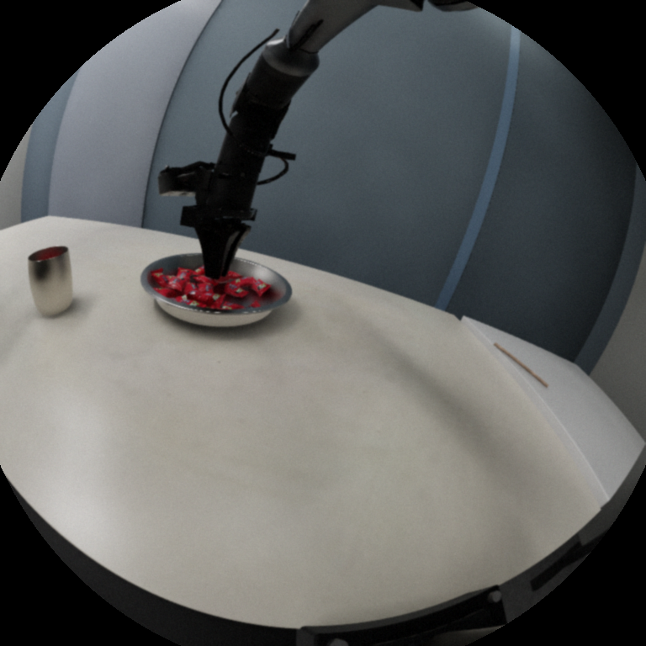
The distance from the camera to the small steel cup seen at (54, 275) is 0.158 meters.
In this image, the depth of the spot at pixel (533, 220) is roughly 0.789 meters.
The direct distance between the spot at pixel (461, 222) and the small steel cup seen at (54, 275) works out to 1.186 meters.
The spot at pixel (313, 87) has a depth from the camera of 0.619 meters.
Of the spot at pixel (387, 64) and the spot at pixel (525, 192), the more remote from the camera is the spot at pixel (525, 192).
